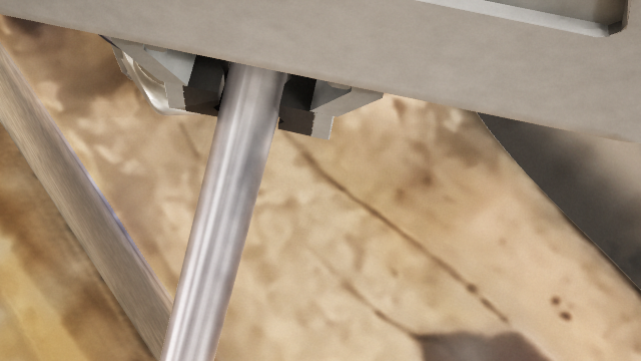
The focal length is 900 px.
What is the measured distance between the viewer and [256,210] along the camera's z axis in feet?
1.29

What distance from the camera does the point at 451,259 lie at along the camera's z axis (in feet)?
1.28

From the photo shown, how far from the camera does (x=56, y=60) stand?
0.42 metres

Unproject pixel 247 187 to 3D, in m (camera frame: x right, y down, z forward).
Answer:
(-0.018, 0.002, 0.223)

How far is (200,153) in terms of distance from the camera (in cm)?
40.4

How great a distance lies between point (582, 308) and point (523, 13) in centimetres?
24.6

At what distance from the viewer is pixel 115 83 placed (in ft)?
1.38

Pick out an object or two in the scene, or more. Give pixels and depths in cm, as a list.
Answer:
- shiny silver rod (224, 232): 21.5 cm

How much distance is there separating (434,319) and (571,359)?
5.9 centimetres

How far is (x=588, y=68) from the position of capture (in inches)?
6.94

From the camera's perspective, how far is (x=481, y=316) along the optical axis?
380 mm

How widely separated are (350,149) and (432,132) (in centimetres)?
4.1

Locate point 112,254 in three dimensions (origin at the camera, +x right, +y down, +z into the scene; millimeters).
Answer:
(-103, 36, 443)

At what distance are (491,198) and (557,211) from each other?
0.03m

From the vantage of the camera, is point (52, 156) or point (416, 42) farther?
point (52, 156)

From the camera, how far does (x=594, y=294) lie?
38.9 cm

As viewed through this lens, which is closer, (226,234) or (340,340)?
(226,234)
